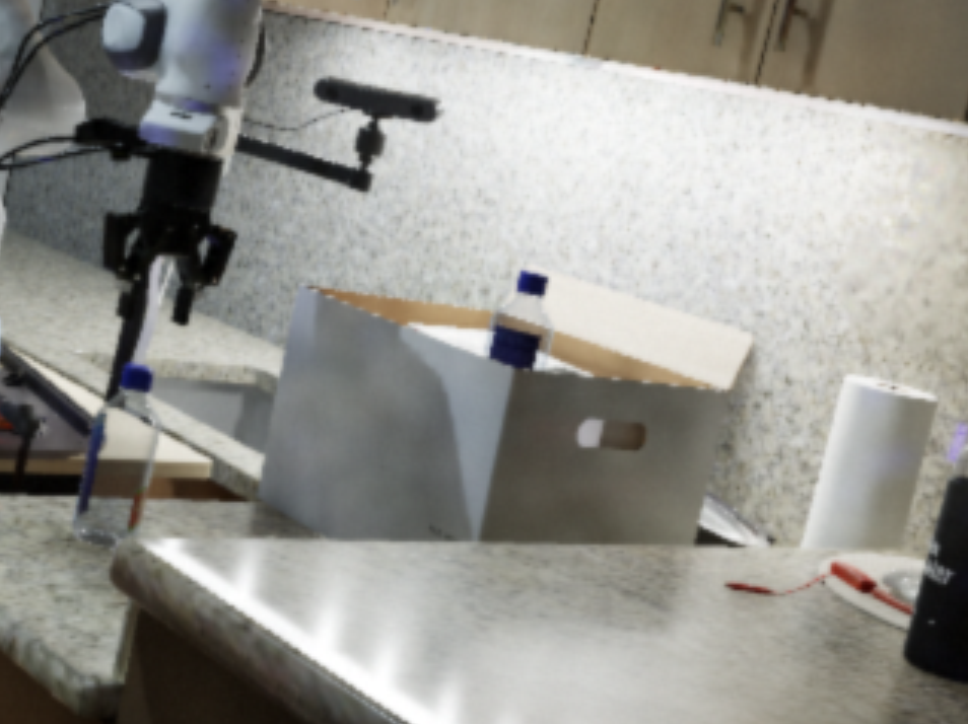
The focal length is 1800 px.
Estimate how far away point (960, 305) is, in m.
2.19
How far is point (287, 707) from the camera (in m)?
1.21
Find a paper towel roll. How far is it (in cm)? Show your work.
Pixel: (844, 503)
Opposite edges: (825, 459), (916, 482)
Apparent span = √((916 - 825)² + (482 - 459)²) = 94 px
True span ≈ 10.4 cm
Distance from the camera = focal length × true span / apparent span = 1800 × 10.4 / 94 = 199.1 cm
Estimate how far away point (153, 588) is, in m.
1.35
